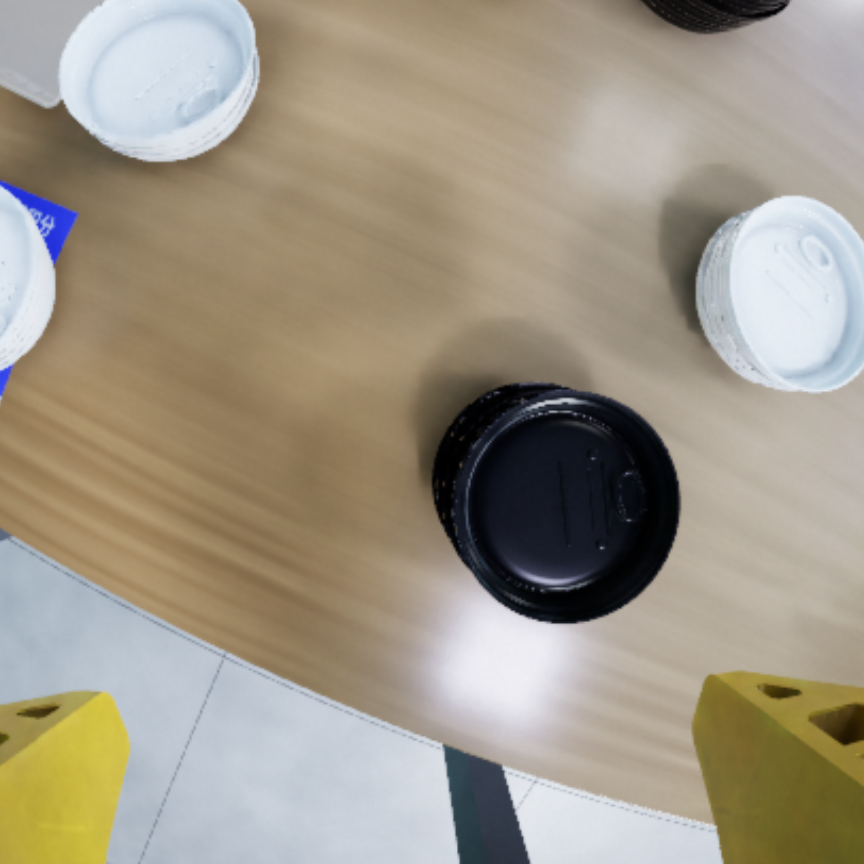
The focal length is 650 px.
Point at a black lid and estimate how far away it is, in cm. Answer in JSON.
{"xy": [592, 462], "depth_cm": 23.6}
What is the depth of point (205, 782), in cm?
140.7
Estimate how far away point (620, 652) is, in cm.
29.2
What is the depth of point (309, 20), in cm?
26.9
